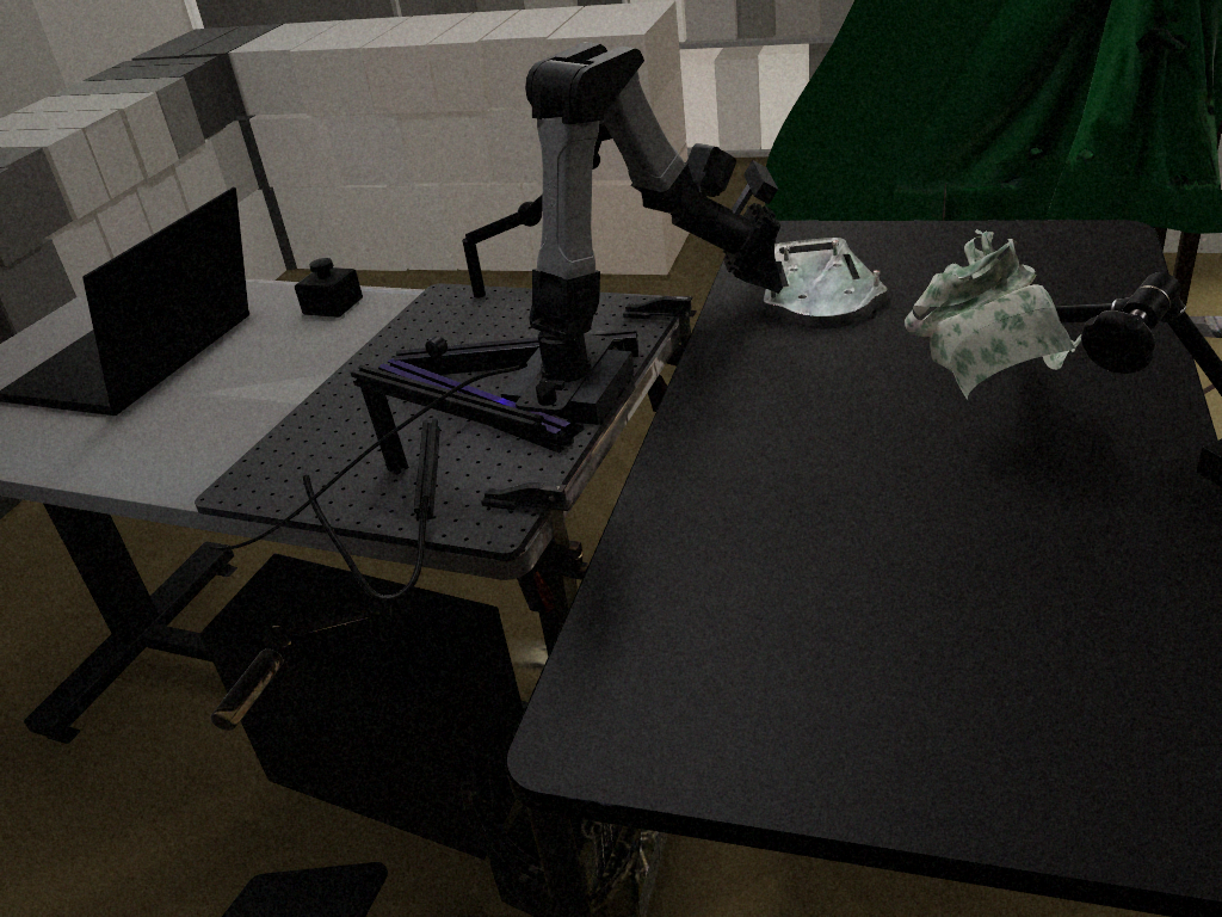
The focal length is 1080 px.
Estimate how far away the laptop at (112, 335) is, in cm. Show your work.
Actual span ≈ 43.0 cm
Endpoints: (21, 404), (240, 239)
Span in pixels = √((240 - 21)² + (404 - 239)²) = 274 px
Distance from the camera = focal length · actual span / span in pixels = 1080 · 43.0 / 274 = 169.5 cm
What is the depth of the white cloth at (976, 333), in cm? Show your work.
Actual span ≈ 13.2 cm
Endpoints: (940, 364), (1034, 285)
Span in pixels = √((1034 - 940)² + (364 - 285)²) = 123 px
Distance from the camera = focal length · actual span / span in pixels = 1080 · 13.2 / 123 = 115.9 cm
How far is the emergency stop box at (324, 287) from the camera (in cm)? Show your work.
Actual span ≈ 10.9 cm
Endpoints: (295, 287), (360, 287)
Span in pixels = 360 - 295 = 65 px
Distance from the camera = focal length · actual span / span in pixels = 1080 · 10.9 / 65 = 181.1 cm
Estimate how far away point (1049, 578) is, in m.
1.132
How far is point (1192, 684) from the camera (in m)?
0.996
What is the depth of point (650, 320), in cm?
167.7
